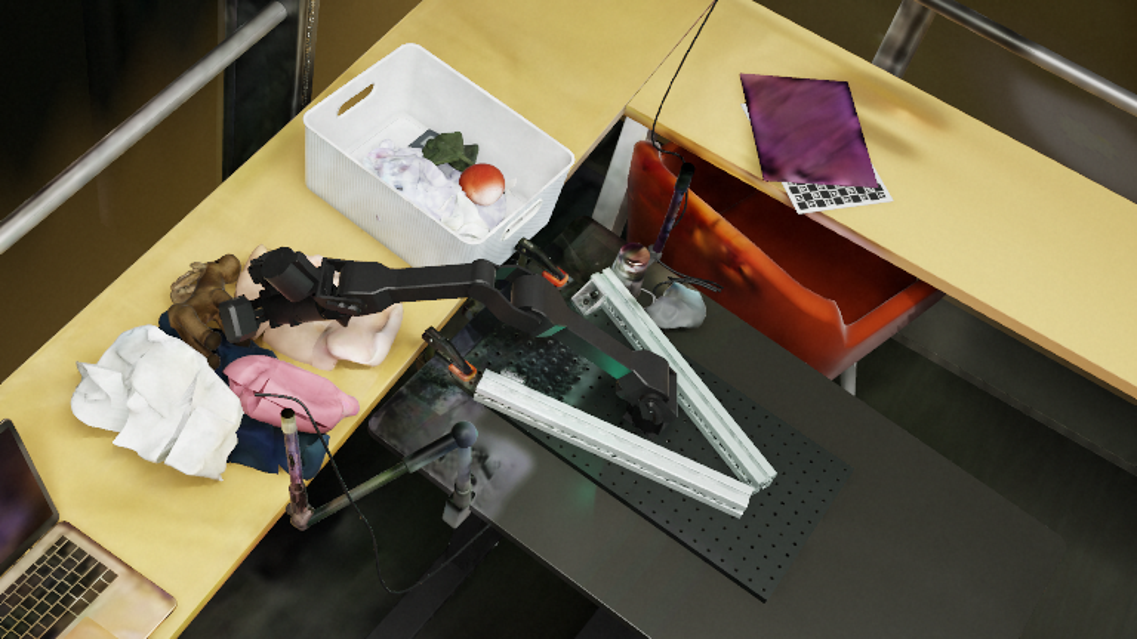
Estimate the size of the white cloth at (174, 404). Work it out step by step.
Physical size ~ 23.5 cm
Edge pixels: (92, 364), (236, 435)
Apparent size = sqrt((236 - 92)**2 + (435 - 364)**2) = 161 px
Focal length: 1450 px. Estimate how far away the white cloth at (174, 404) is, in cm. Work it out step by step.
Depth = focal length * physical size / apparent size = 1450 * 23.5 / 161 = 211.6 cm
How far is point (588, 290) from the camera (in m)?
2.45
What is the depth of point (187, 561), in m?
2.05
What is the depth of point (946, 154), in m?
2.90
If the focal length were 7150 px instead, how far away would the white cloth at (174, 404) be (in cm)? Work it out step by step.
Depth = focal length * physical size / apparent size = 7150 * 23.5 / 161 = 1043.6 cm
